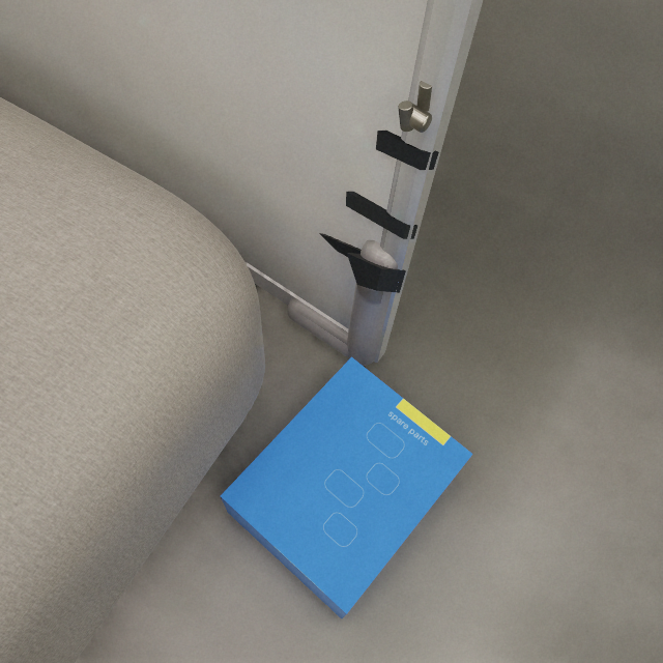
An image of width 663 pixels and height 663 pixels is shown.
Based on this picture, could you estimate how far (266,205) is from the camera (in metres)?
0.713

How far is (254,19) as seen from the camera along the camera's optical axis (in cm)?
50.4

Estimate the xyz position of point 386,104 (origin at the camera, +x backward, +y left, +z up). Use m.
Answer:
(-0.487, -0.040, 0.165)

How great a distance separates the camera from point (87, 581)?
495 millimetres

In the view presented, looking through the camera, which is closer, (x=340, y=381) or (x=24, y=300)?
(x=24, y=300)

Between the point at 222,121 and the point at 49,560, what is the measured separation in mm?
412

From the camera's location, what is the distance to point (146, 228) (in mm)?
512

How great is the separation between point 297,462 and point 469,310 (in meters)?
0.333

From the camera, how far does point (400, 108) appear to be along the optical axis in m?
0.452

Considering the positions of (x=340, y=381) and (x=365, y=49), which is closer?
(x=365, y=49)

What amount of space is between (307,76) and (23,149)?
23.2 centimetres

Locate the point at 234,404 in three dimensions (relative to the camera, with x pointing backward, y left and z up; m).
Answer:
(-0.610, 0.088, -0.066)

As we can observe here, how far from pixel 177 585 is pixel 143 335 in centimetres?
37.0

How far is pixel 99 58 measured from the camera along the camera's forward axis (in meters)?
0.692

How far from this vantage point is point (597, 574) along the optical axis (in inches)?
29.62

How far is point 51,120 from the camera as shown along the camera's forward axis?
90.0cm

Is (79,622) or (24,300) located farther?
(79,622)
